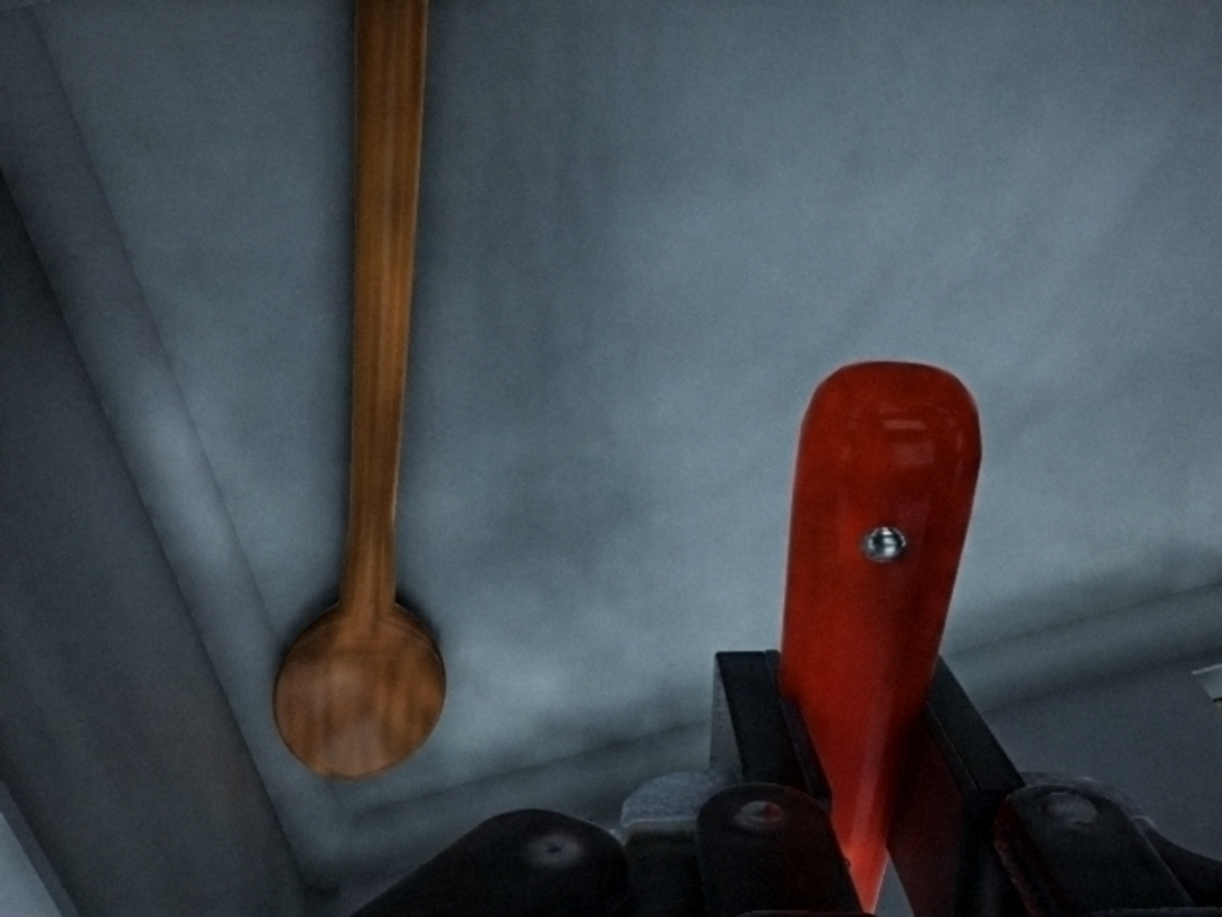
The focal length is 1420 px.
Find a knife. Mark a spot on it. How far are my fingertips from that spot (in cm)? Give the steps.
Where the fingertips would meet: at (824, 728), depth ≈ 17.1 cm
Knife: at (914, 456), depth ≈ 12.8 cm
Forward = object depth - fingertip depth = 12.8 - 17.1 = -4.3 cm
Right of the fingertips ≈ 0.2 cm
Down from the fingertips ≈ -3.3 cm
Distance = sqrt(forward^2 + right^2 + down^2) = sqrt((-4.3)^2 + 0.2^2 + (-3.3)^2) = 5.4 cm
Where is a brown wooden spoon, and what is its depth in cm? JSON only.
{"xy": [373, 709], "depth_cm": 36.1}
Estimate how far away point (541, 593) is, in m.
0.358
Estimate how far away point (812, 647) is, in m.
0.145
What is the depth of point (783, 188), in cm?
31.4
